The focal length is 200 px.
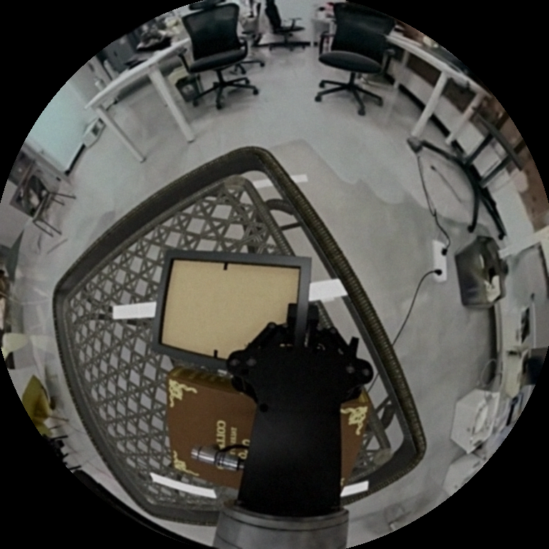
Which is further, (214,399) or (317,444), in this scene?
(214,399)

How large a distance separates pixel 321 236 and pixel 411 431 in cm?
32.3

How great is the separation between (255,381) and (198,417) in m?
0.132

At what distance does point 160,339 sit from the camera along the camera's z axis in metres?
0.173

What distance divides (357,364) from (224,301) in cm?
12.7

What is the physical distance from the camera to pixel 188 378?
0.174 meters

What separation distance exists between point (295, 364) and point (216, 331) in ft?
0.309

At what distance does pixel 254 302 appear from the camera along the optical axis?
17.6 centimetres

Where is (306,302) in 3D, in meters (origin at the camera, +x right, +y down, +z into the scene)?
(0.027, 0.024, 0.166)

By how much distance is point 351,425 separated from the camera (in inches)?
5.65

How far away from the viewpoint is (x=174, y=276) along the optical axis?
19.0 centimetres

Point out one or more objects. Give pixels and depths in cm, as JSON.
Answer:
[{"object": "black bin", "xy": [475, 286], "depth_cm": 66.0}, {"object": "swivel chair", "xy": [219, 98], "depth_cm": 120.6}, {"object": "desk", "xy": [416, 132], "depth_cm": 97.0}]

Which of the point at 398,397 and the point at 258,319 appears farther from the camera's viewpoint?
the point at 398,397

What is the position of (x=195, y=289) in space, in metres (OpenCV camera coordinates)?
(-0.079, 0.015, 0.184)

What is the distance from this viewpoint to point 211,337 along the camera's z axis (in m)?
0.172

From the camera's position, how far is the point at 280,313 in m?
0.172

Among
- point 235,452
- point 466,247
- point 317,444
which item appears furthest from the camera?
point 466,247

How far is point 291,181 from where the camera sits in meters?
0.263
